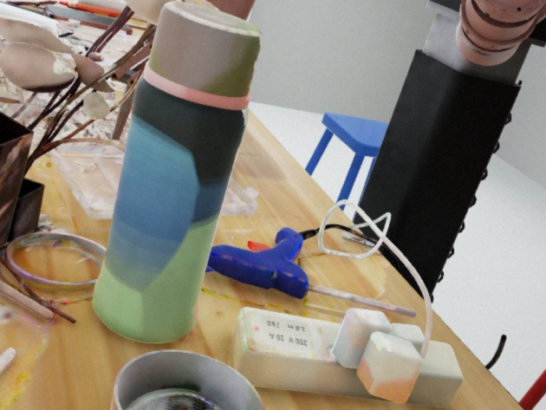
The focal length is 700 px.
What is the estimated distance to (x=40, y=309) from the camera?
0.50m

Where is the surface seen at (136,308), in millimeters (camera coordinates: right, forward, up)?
(-96, 497, -73)

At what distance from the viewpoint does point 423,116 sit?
115.3cm

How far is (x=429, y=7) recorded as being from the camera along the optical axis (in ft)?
3.81

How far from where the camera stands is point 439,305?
7.835 feet

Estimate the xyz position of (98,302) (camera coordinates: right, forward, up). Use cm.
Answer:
(-12.7, 51.4, -7.1)

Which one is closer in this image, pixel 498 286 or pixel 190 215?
pixel 190 215

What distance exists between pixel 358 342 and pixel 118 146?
23.8 cm

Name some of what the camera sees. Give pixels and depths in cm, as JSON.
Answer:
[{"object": "blue hot glue gun", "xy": [234, 264], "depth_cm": 61.3}, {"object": "thermos", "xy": [136, 296], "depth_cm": 49.5}, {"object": "white power strip", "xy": [260, 335], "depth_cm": 50.4}]

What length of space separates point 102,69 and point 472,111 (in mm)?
728

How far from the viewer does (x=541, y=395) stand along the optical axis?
161.5 cm

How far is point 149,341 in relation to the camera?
0.51 m

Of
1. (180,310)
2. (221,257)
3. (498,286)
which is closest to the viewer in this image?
(180,310)

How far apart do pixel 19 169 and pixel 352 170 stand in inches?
70.05

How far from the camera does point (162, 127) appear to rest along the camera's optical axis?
1.465ft

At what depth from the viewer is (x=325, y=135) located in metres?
2.44

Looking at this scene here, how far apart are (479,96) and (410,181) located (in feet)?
0.58

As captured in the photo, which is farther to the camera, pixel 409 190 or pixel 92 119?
pixel 409 190
